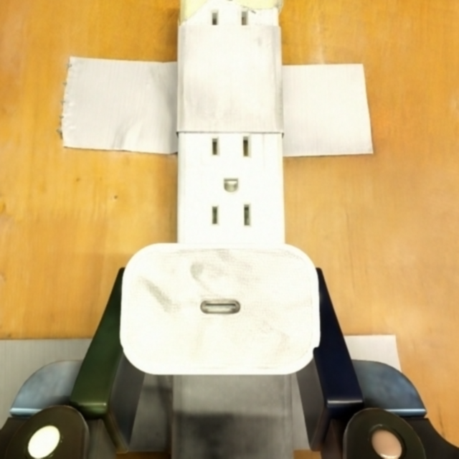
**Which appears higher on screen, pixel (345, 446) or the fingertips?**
the fingertips

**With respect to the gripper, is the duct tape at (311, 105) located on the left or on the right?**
right

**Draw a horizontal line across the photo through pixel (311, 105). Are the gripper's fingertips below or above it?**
below

